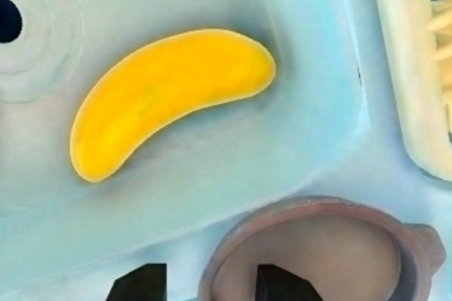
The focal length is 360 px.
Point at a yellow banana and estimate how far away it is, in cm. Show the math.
Position in the image: (157, 79)
Endpoints: (70, 142), (253, 40)
Span in pixels = sqrt((253 - 70)^2 + (142 - 40)^2) = 210 px
Physical span: about 7.6 cm
Distance = focal length * physical span / span in pixels = 360 * 7.6 / 210 = 13.0 cm
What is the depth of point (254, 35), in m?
0.141
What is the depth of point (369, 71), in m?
0.089
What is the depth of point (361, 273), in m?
0.111
